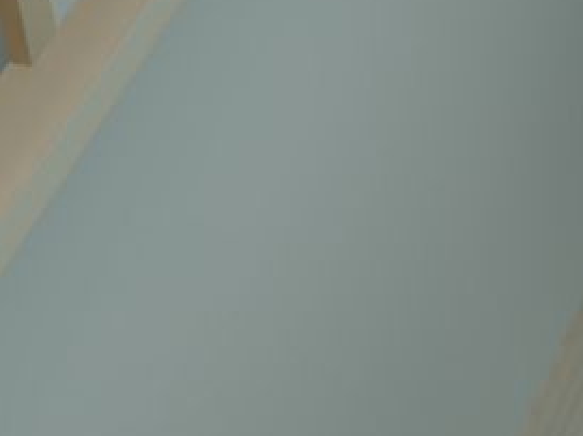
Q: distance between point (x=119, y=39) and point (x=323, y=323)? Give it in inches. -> 6.8 inches
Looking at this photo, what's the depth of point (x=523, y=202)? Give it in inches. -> 31.0 inches
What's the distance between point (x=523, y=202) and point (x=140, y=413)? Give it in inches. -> 8.1 inches
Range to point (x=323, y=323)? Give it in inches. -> 26.7 inches
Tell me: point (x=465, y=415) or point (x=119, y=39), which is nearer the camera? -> Point (x=119, y=39)
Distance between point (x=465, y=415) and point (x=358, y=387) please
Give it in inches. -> 3.0 inches
